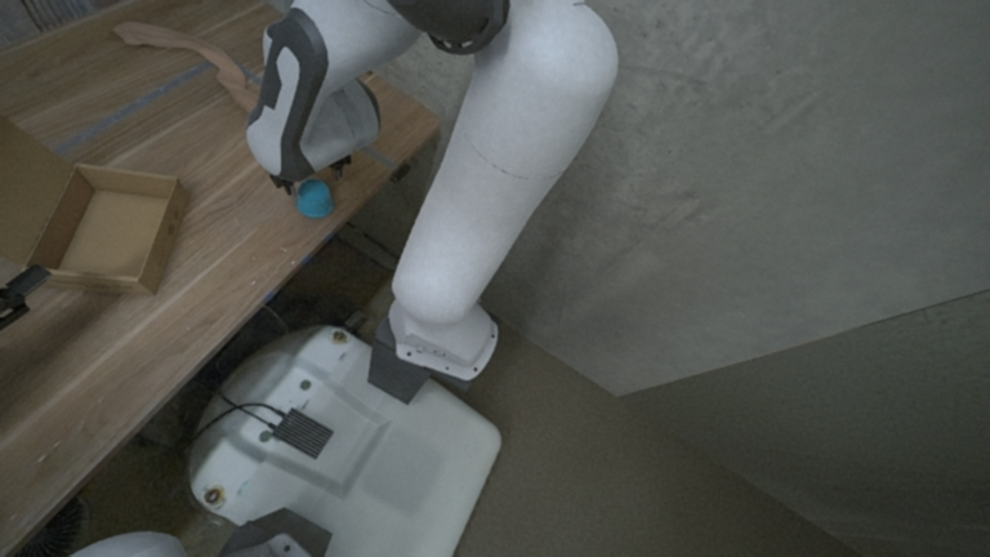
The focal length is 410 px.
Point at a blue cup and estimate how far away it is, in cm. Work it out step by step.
Pixel: (317, 191)
Edge pixels: (314, 179), (314, 217)
Size in pixels = 217 - 179 = 38 px
Real size ≈ 7.9 cm
Distance = focal length * real size / size in pixels = 410 * 7.9 / 38 = 85.2 cm
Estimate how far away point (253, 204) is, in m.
0.827
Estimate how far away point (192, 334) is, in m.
0.697
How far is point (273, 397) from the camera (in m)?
1.152
